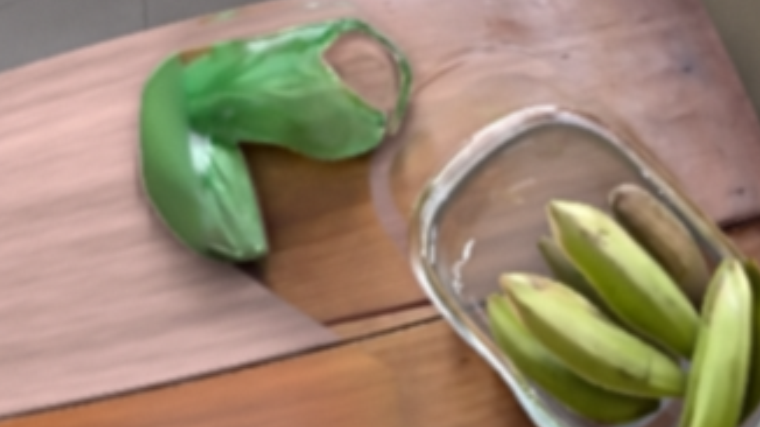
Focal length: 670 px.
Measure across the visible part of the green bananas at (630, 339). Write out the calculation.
True size: about 13.2 cm
Endpoints: (580, 416), (694, 243)
Apparent size = sqrt((694 - 580)^2 + (416 - 243)^2) = 207 px
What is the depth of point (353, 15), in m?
0.54
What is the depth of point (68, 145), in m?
0.50
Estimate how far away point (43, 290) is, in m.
0.45
